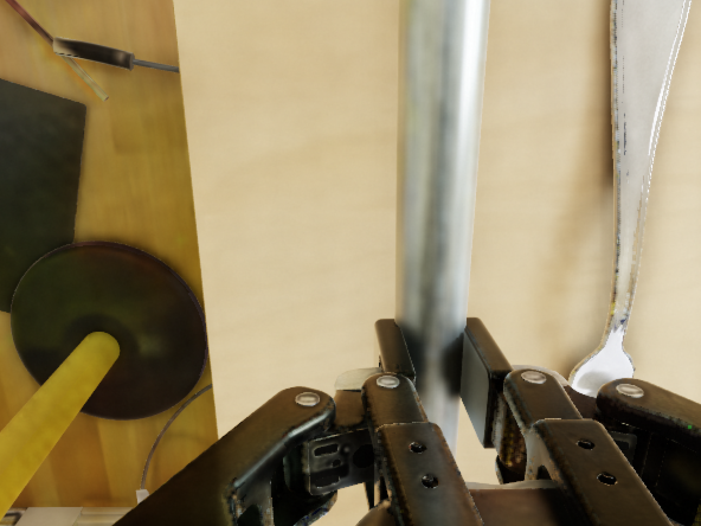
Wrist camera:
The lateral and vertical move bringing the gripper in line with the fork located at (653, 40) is 7.5 cm to the right and 8.5 cm up.
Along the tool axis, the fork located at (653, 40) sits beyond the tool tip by 4.9 cm.
